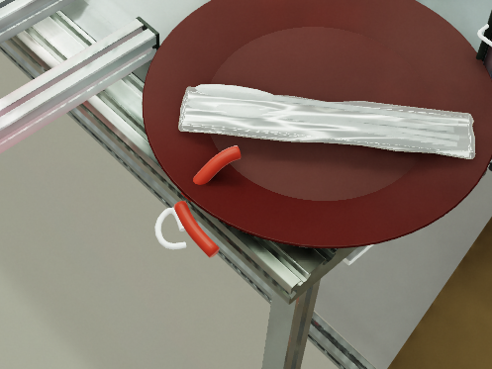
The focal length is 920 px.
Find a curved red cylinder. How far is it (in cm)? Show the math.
Pixel: (198, 234)
Edge pixels: (176, 203), (214, 256)
Apparent span = sqrt((214 - 176)^2 + (256 - 203)^2) = 65 px
Real span: about 5.7 cm
Depth = focal length * real span / apparent span = 920 * 5.7 / 65 = 80.7 cm
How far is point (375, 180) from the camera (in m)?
0.798
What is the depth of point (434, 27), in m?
0.887
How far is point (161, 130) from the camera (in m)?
0.809
